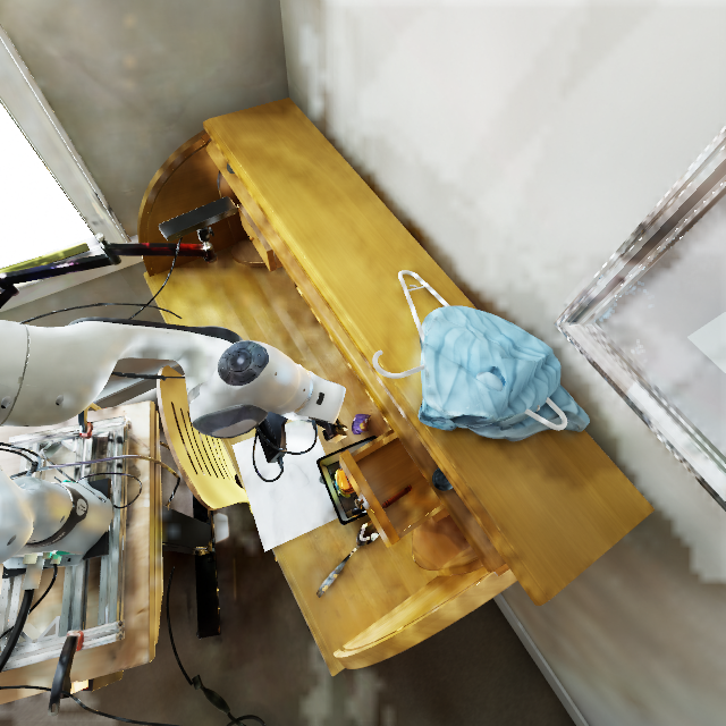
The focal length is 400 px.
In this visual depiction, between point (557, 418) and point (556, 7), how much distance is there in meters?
0.549

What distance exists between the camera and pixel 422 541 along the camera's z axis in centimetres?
96.3

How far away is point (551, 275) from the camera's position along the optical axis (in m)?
0.652

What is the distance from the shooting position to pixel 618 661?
3.315 ft

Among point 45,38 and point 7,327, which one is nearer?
point 7,327

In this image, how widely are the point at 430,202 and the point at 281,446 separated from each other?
57.5 cm

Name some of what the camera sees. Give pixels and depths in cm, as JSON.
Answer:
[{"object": "blue cloth", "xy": [490, 368], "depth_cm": 62.4}]

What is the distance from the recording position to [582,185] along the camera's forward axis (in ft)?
1.772

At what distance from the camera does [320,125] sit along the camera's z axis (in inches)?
43.76

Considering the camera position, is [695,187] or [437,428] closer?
[695,187]

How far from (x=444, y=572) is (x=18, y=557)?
91.9 centimetres

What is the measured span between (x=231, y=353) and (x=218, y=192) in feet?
2.822

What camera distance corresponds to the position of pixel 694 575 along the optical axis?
0.673 metres

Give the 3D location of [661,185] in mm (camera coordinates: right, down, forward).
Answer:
(341, -203, 459)

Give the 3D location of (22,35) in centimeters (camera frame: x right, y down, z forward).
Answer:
(-69.1, -66.4, 81.5)

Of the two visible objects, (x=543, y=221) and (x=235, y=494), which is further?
(x=235, y=494)

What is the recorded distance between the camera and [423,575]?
3.104 feet

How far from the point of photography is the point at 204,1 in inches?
36.48
